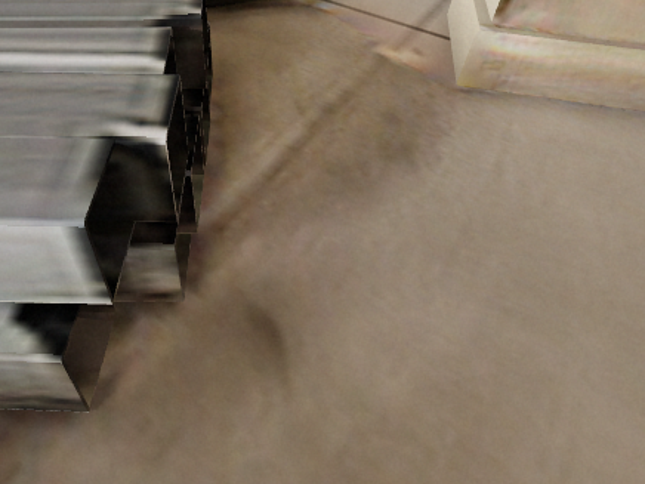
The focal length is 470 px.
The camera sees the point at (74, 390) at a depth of 3.4 inches.
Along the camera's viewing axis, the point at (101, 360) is 4.0 inches out.
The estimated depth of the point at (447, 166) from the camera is 6.1 inches.
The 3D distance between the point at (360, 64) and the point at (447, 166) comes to 2.5 inches.
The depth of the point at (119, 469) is 3.6 inches.
